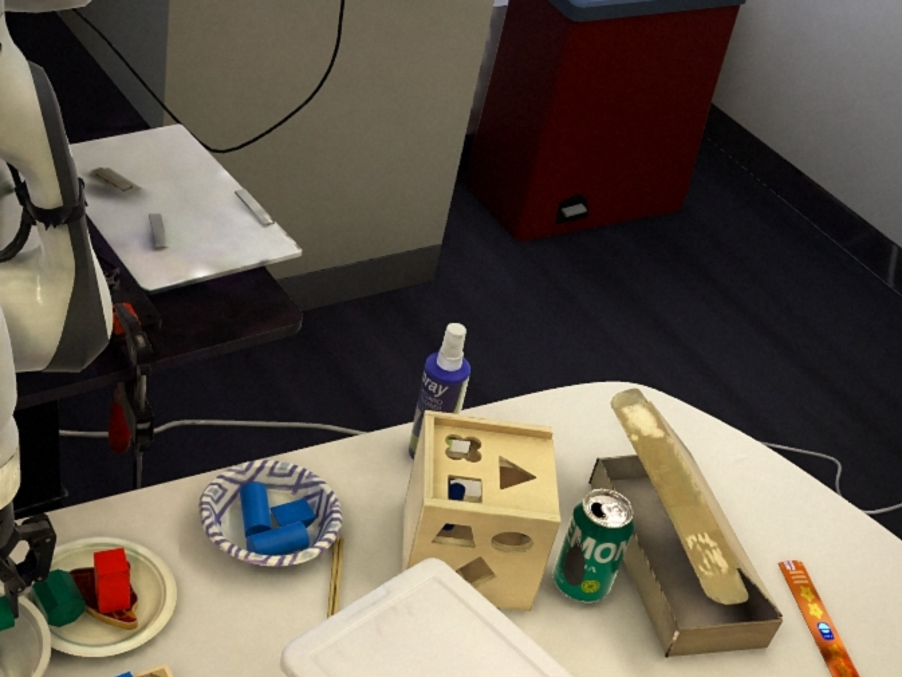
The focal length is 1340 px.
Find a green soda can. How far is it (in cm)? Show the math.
Pixel: (602, 522)
Edge pixels: (574, 599), (614, 492)
Apparent span = sqrt((614 - 574)^2 + (599 - 492)^2) = 114 px
True span: about 12.6 cm
Depth = focal length * true span / apparent span = 1340 * 12.6 / 114 = 148.1 cm
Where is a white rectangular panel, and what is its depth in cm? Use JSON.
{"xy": [178, 191], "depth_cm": 162.0}
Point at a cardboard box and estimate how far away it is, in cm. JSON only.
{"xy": [670, 499], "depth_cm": 140.8}
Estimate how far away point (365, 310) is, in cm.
298.6
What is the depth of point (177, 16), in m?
2.313
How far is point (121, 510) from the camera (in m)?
1.431
